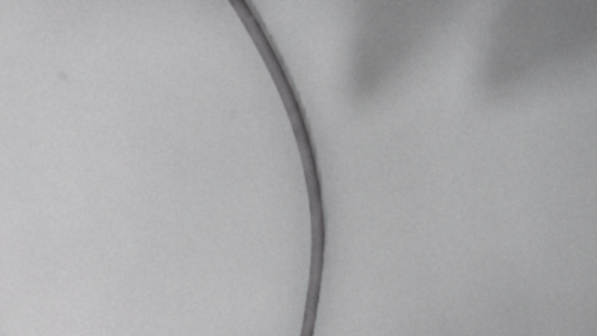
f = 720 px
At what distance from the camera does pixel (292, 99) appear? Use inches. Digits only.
6.0
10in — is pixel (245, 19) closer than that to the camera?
Yes.
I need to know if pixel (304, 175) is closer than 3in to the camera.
No.
